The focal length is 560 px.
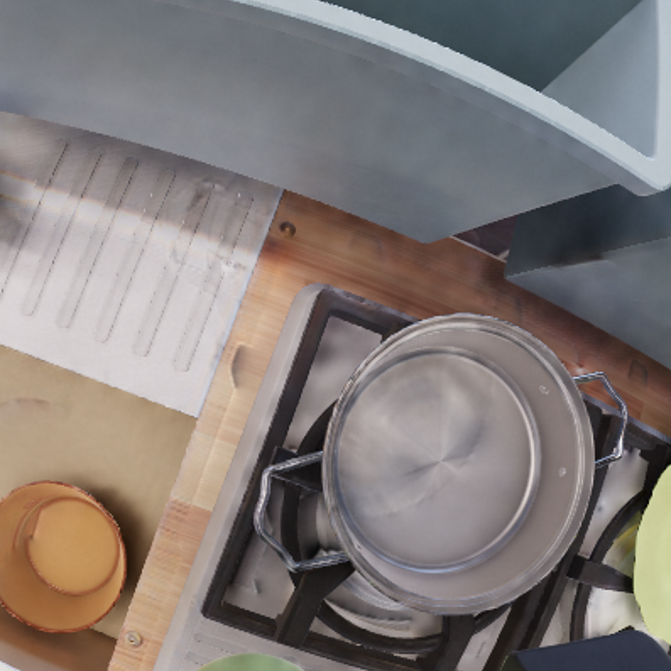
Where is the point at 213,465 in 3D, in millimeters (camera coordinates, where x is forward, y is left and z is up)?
(219, 49, -53)

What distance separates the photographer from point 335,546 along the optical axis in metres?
0.206

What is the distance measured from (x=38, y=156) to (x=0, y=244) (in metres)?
0.045

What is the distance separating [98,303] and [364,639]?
17.5 cm

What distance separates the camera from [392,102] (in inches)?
3.82

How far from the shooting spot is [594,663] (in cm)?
4.7

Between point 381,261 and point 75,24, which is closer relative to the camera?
point 75,24

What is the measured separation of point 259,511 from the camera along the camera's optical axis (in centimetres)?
16.4

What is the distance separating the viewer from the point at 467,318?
0.598 feet

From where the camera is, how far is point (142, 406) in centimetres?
30.5

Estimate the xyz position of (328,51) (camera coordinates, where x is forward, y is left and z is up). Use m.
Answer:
(0.085, -0.001, 0.047)

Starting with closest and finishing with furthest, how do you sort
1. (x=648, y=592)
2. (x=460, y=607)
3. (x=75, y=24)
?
(x=75, y=24) → (x=460, y=607) → (x=648, y=592)

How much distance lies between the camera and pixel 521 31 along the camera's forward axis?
11.7cm

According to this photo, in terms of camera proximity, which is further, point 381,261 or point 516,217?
point 381,261

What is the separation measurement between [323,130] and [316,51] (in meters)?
0.037

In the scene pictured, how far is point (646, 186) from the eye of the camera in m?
0.080

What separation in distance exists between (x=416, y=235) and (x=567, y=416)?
83 mm
